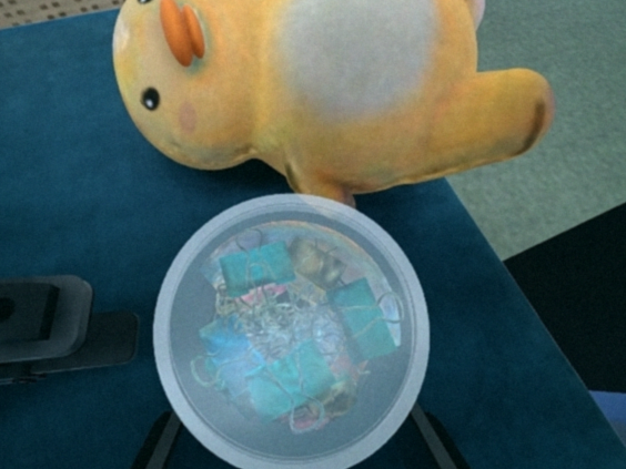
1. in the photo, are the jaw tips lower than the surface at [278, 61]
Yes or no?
Yes.
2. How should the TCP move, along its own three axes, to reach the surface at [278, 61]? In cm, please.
0.8cm left / 15.1cm up / 3.0cm forward.
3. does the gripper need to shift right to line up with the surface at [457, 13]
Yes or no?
Yes.
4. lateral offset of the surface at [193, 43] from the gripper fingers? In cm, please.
4.3cm left.
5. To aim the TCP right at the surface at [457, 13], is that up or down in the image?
Up.
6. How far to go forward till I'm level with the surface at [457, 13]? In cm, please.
Approximately 3.1cm.
